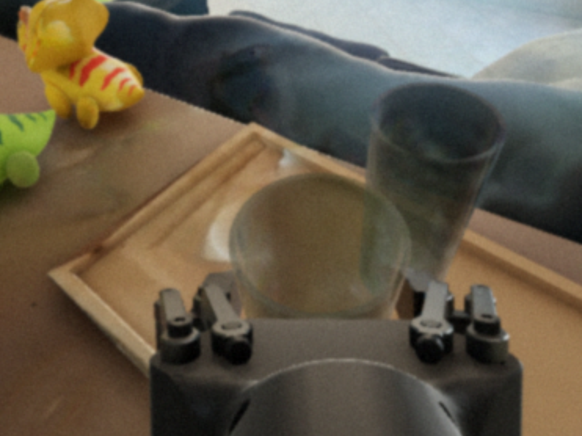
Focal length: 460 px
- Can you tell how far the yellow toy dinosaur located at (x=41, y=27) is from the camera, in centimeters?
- 40.3 centimeters
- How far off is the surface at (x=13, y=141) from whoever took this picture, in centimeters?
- 39.8 centimeters
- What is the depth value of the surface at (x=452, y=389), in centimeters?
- 10.8 centimeters
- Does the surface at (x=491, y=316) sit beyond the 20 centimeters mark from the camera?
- no
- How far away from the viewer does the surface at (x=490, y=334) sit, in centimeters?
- 11.7 centimeters
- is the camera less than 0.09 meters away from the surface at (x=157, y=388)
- no
